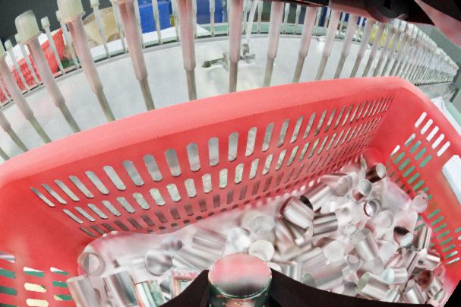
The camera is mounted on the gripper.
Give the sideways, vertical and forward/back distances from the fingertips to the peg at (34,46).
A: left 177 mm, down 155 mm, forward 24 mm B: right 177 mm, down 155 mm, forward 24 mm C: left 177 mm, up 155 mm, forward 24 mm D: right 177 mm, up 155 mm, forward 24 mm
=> C
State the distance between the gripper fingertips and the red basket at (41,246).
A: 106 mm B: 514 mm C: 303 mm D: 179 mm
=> D
